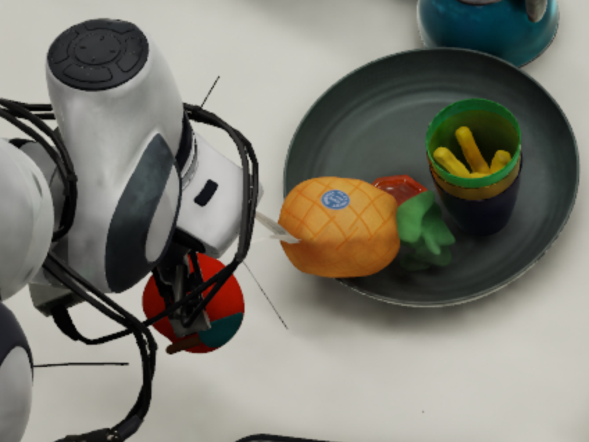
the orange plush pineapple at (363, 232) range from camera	206 centimetres
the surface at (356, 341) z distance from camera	213 centimetres
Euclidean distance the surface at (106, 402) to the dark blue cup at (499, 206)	36 centimetres
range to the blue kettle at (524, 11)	220 centimetres
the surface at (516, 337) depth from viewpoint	211 centimetres
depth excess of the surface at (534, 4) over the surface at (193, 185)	36 centimetres
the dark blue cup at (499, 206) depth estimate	209 centimetres
